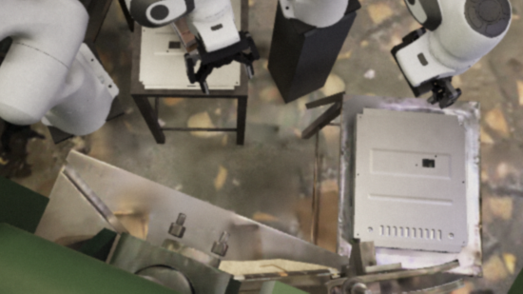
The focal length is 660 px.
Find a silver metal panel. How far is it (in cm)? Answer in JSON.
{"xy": [435, 202], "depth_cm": 143.2}
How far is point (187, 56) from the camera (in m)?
1.275
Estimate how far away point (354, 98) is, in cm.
154.7
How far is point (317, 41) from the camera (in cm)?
166.5
